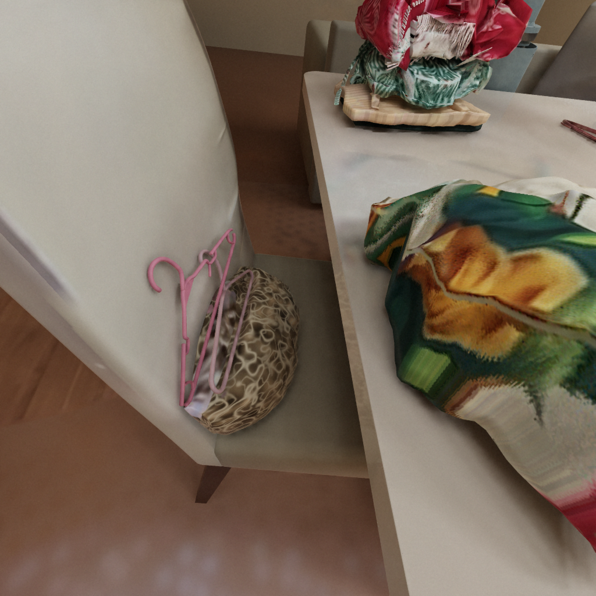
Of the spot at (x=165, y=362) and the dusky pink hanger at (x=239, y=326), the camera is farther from the dusky pink hanger at (x=239, y=326).
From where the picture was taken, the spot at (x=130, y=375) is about 315 millimetres away.
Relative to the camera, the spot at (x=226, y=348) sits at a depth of 448 millimetres.
